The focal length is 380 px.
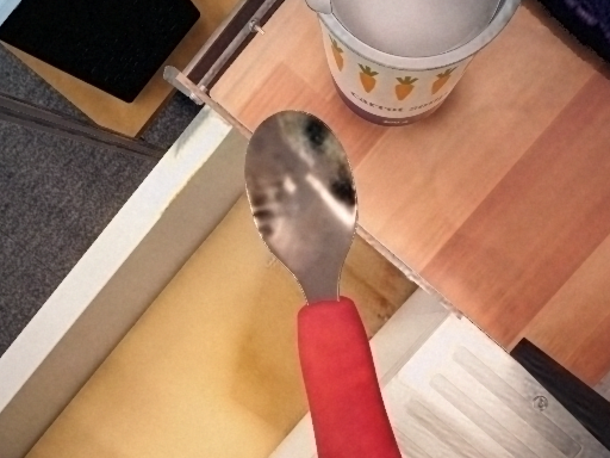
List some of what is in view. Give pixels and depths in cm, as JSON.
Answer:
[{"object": "spoon", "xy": [304, 222], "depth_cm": 10.8}]

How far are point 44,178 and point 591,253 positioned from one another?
0.876 meters

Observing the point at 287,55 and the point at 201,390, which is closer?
the point at 287,55

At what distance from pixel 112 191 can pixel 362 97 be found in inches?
28.46

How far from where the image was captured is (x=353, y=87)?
151 millimetres

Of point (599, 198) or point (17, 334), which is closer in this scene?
point (599, 198)

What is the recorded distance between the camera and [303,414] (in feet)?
0.974

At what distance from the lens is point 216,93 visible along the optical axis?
0.199m

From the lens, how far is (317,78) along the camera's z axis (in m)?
0.191

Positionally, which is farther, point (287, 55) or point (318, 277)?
point (287, 55)

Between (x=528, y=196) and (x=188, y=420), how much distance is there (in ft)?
0.962

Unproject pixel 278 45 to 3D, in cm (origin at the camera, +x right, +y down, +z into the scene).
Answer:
(-1.1, -8.7, 19.3)

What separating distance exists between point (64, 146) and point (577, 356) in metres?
0.860

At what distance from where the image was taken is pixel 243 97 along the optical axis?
0.645ft

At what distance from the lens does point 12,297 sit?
31.97 inches

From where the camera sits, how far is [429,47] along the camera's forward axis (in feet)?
0.384

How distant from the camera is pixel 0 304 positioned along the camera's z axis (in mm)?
816

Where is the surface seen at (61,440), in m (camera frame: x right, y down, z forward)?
(-0.187, 0.168, 0.327)
